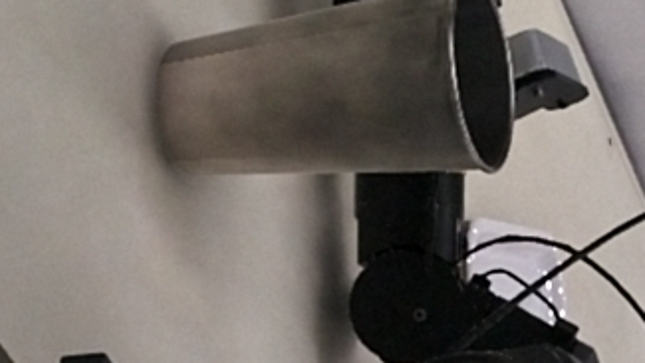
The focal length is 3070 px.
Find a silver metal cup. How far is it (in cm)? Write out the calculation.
Pixel: (384, 80)
Endpoints: (157, 75), (511, 73)
Apparent size = sqrt((511 - 157)^2 + (75 - 73)^2) = 354 px
Real size: about 16.1 cm
Distance from the camera = focal length * real size / apparent size = 3070 * 16.1 / 354 = 139.6 cm
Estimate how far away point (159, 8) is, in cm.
139.5
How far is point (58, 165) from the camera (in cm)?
127.6
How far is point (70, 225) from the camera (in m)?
1.281
